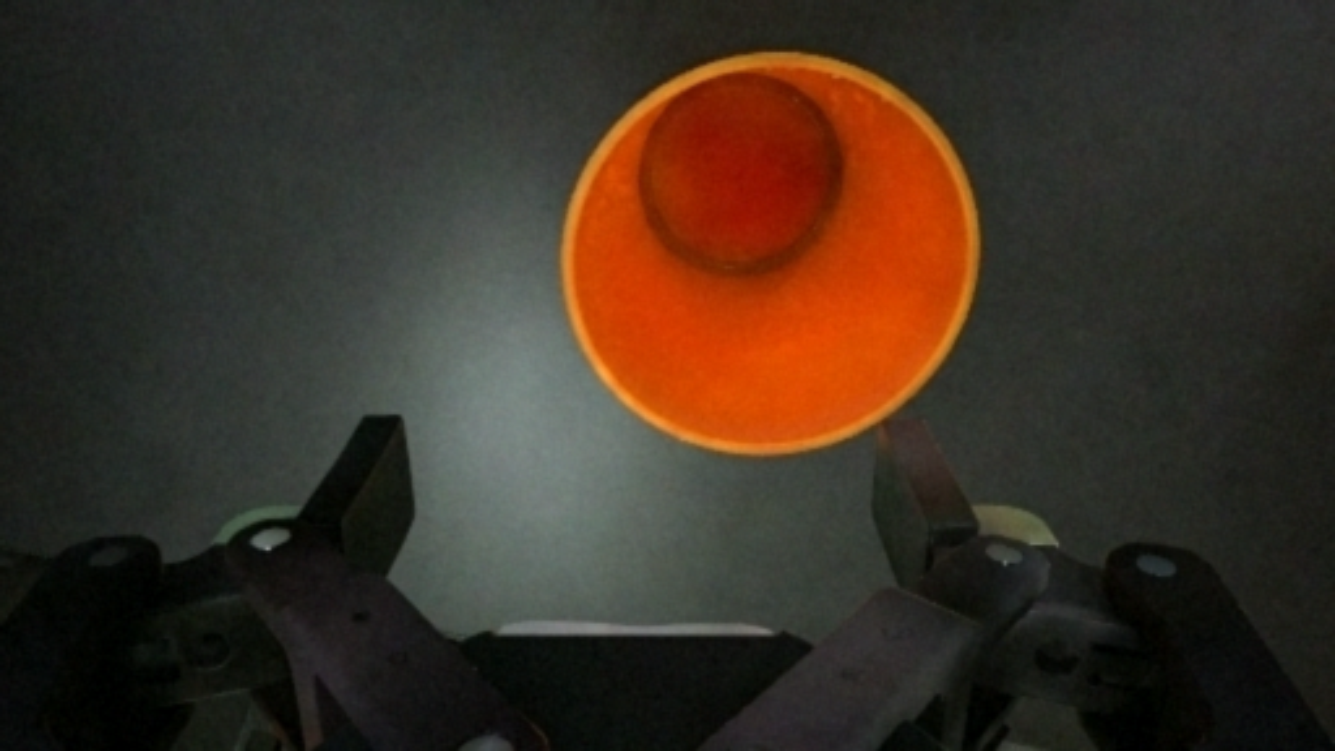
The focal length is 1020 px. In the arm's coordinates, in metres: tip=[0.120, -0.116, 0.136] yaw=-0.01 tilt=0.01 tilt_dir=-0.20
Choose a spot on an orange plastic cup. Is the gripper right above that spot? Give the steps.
Orange plastic cup: at (760, 306)
Where the gripper would land: (649, 285)
Offset right in the picture ≈ 0.028 m
Offset up in the picture ≈ 0.002 m
Picture right, in the arm's axes = (cos(yaw), sin(yaw)) = (cos(-0.01), sin(-0.01)) = (1.000, -0.010)
Picture up, in the arm's axes = (-sin(yaw), cos(yaw)) = (0.010, 1.000)
Move = offset right × picture right + offset up × picture up = 0.028 × (1.000, -0.010) + 0.002 × (0.010, 1.000) = (0.028, 0.002) m
New position = tip + move = (0.120, -0.116) + (0.028, 0.002) = (0.148, -0.114) m
Distance to move = √(0.028² + 0.002²) = 0.028 m
Lined up (within 0.02 m)? 0.028 ≥ 0.02, so no
